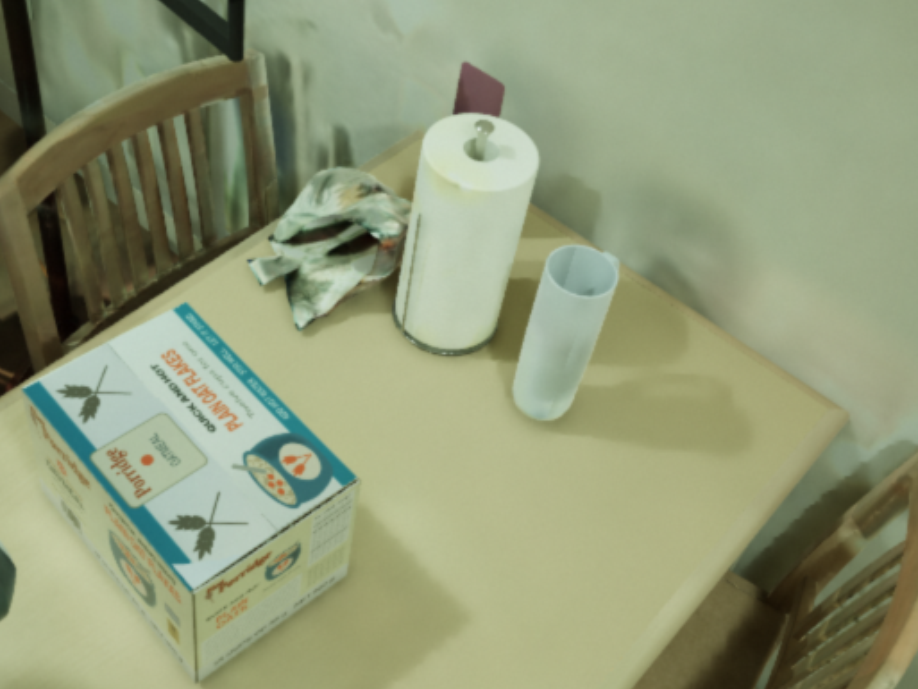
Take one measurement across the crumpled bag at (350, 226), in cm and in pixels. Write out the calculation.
True size ≈ 20.0 cm
Endpoints: (289, 305), (384, 184)
Apparent size = √((384 − 289)² + (305 − 184)²) = 154 px
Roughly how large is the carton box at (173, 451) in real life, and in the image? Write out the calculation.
True size ≈ 34.3 cm
Endpoints: (92, 349), (298, 608)
Apparent size = √((298 − 92)² + (608 − 349)²) = 331 px
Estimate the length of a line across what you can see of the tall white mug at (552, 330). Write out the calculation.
True size ≈ 8.0 cm
Endpoints: (528, 323), (595, 342)
Apparent size = √((595 − 528)² + (342 − 323)²) = 70 px
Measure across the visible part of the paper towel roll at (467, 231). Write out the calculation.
True size ≈ 13.3 cm
Endpoints: (410, 221), (518, 241)
Apparent size = √((518 − 410)² + (241 − 221)²) = 110 px
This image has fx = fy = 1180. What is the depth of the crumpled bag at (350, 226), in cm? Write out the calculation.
Distance from the camera = focal length × true size / apparent size = 1180 × 20.0 / 154 = 153.2 cm
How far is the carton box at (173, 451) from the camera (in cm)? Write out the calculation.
Distance from the camera = focal length × true size / apparent size = 1180 × 34.3 / 331 = 122.3 cm
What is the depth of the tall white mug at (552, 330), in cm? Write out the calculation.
Distance from the camera = focal length × true size / apparent size = 1180 × 8.0 / 70 = 134.9 cm
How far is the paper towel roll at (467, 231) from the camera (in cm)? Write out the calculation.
Distance from the camera = focal length × true size / apparent size = 1180 × 13.3 / 110 = 142.7 cm
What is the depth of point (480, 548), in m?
1.333
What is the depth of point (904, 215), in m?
1.338
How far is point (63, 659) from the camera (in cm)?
119.0
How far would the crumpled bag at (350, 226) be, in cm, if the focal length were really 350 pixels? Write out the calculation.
Distance from the camera = focal length × true size / apparent size = 350 × 20.0 / 154 = 45.5 cm
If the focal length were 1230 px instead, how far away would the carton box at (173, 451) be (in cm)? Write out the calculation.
Distance from the camera = focal length × true size / apparent size = 1230 × 34.3 / 331 = 127.5 cm
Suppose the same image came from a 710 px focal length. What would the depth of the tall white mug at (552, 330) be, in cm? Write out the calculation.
Distance from the camera = focal length × true size / apparent size = 710 × 8.0 / 70 = 81.1 cm
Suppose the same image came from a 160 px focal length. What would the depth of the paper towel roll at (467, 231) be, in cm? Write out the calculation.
Distance from the camera = focal length × true size / apparent size = 160 × 13.3 / 110 = 19.3 cm
